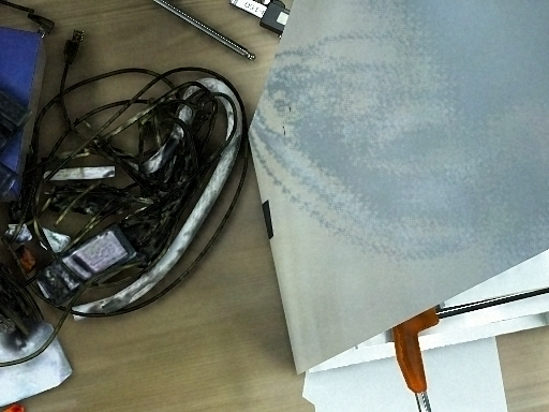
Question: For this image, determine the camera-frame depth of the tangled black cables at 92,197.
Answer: Approx. 1.33 m.

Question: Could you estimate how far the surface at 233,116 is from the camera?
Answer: Approx. 1.37 m.

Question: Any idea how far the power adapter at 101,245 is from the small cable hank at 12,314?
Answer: Approx. 0.12 m.

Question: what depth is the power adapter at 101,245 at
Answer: Approx. 1.30 m.

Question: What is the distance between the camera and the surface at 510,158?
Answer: Approx. 0.55 m.

